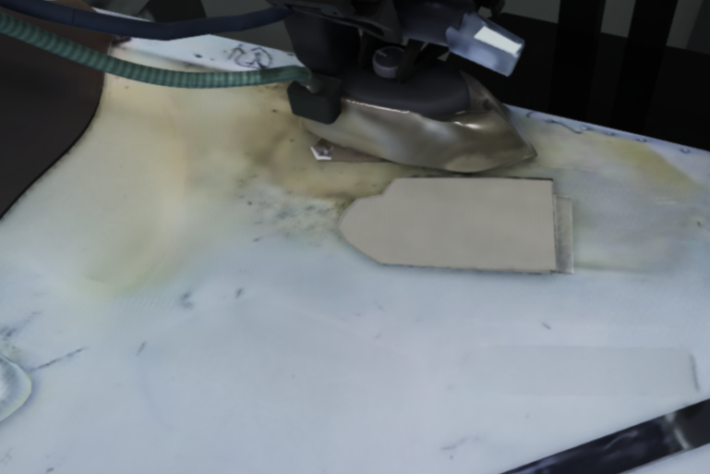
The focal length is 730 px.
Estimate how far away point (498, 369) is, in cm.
45.2
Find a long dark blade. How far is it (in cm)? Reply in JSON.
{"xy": [607, 460], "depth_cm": 41.4}
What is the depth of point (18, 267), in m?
0.504
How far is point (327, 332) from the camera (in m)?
0.470
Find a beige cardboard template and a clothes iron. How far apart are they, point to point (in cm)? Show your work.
Beige cardboard template: at (511, 229), depth ≈ 51.1 cm
Clothes iron: at (473, 138), depth ≈ 53.2 cm
Gap in the image plane ≈ 7.0 cm
Depth gap = 53.2 − 51.1 = 2.1 cm
Straight-line distance = √(gap in the image plane² + depth gap²) = √(7.0² + 2.1²) = 7.3 cm
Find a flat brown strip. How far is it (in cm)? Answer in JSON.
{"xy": [330, 150], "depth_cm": 56.3}
